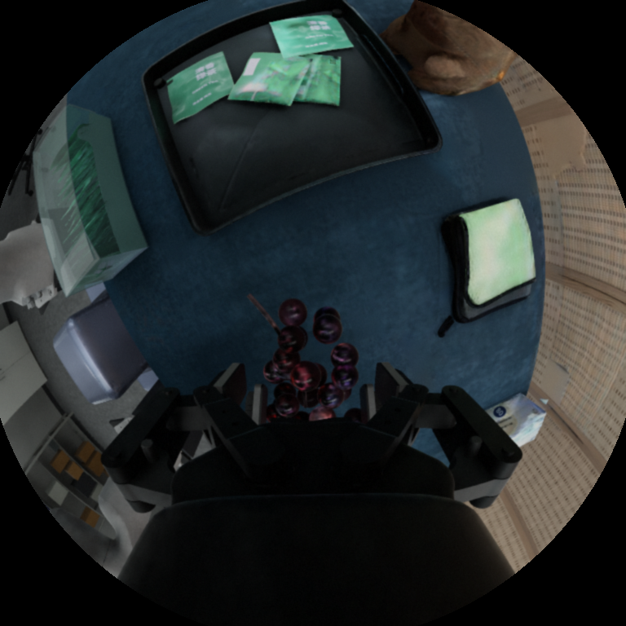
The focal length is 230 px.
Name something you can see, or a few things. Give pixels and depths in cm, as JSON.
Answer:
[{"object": "black tray", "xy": [292, 152], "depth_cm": 19.4}, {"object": "clear box", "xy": [81, 251], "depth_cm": 13.7}, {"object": "green tea sachet", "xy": [259, 85], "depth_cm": 15.3}]

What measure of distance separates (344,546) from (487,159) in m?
0.364

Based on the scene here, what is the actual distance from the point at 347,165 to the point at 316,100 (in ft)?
0.281

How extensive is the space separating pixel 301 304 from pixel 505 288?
286mm

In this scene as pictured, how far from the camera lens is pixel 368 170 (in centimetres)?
20.6

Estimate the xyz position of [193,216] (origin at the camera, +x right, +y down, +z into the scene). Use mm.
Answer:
(-120, -97, 193)

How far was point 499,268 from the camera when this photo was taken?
218 mm

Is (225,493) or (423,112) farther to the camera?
(423,112)

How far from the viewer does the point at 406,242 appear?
236 millimetres

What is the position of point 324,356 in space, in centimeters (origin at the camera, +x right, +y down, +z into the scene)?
(1.4, 5.7, 29.2)

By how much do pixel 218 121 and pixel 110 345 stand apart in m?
0.473

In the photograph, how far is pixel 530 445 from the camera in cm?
53.9

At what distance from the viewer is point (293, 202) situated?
22.1 centimetres

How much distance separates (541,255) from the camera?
23.1 cm

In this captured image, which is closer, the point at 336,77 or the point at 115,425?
the point at 336,77

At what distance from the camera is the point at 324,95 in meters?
0.164

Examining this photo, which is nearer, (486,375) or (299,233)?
(299,233)

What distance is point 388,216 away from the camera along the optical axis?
0.740ft
